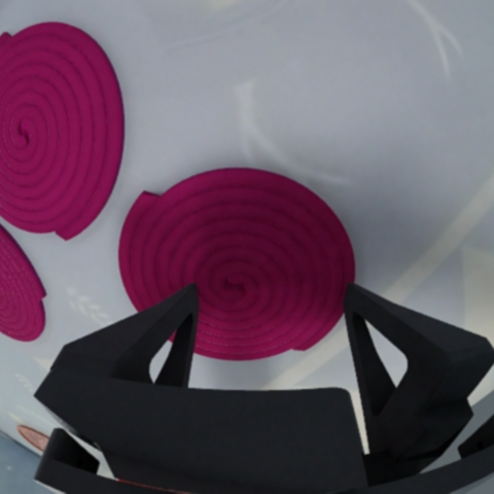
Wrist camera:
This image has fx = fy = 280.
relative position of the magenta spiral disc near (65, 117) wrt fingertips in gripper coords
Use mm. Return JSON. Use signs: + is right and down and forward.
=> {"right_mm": -99, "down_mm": -88, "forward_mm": 14}
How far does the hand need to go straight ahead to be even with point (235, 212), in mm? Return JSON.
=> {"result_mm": 13}
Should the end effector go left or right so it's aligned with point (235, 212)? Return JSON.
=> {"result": "left"}
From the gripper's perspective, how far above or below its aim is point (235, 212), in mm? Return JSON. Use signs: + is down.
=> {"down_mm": -36}
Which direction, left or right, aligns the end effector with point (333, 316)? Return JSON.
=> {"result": "right"}
